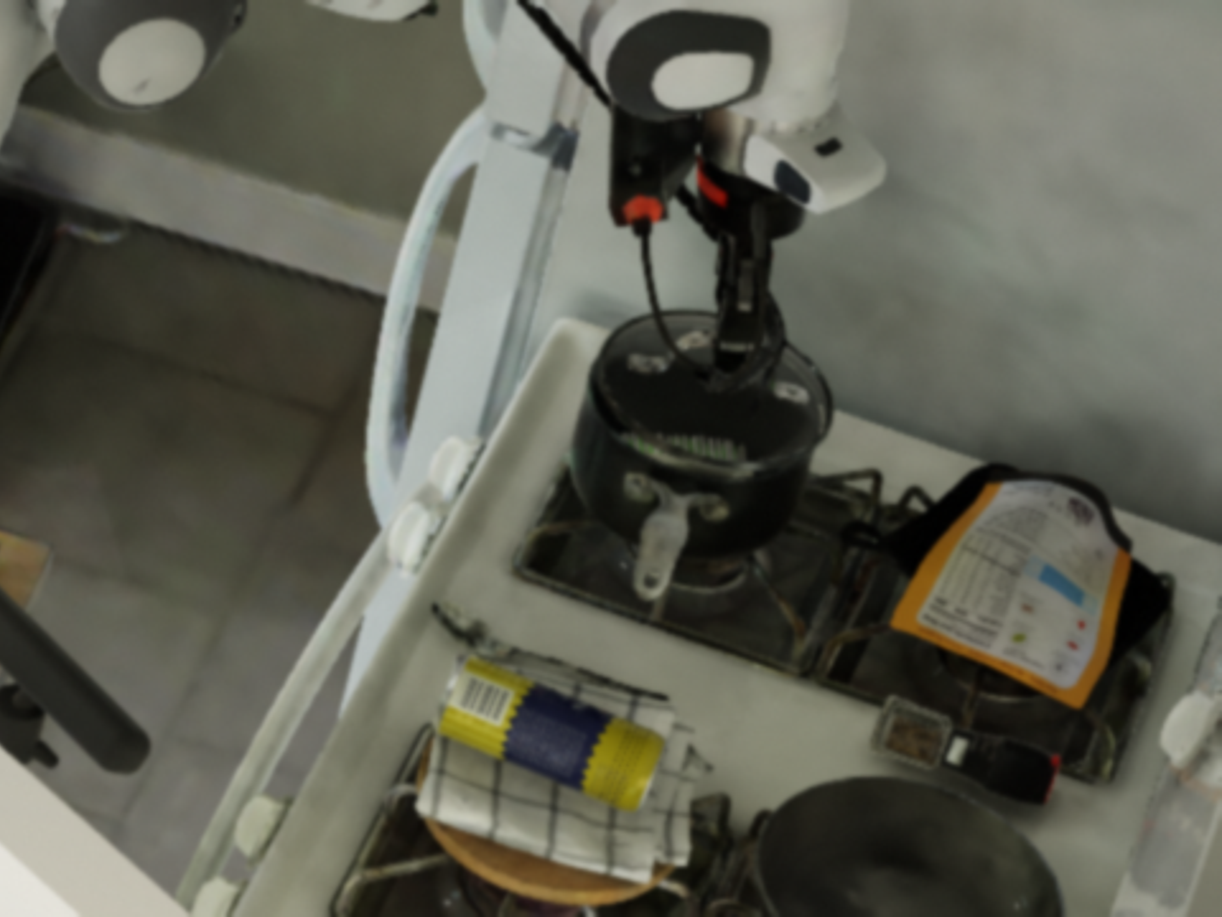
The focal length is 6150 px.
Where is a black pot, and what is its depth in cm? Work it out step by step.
Pixel: (752, 520)
Edge pixels: (570, 456), (768, 543)
Size in pixels = √((768 - 570)² + (543 - 456)²) = 216 px
Actual size ≈ 14.9 cm
Distance = focal length · actual size / size in pixels = 6150 · 14.9 / 216 = 424.2 cm
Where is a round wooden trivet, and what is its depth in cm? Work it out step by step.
Pixel: (568, 885)
Edge pixels: (448, 852), (648, 890)
Size in pixels = √((648 - 448)² + (890 - 852)²) = 204 px
Actual size ≈ 13.1 cm
Distance = focal length · actual size / size in pixels = 6150 · 13.1 / 204 = 394.9 cm
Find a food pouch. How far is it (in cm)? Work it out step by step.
Pixel: (1019, 571)
Edge pixels: (944, 534), (1117, 610)
Size in pixels = √((1117 - 944)² + (610 - 534)²) = 189 px
Actual size ≈ 13.0 cm
Distance = focal length · actual size / size in pixels = 6150 · 13.0 / 189 = 423.0 cm
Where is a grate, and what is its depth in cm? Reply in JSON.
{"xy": [836, 554], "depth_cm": 427.6}
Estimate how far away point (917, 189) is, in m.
4.347
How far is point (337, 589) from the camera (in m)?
5.621
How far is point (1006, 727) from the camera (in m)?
4.249
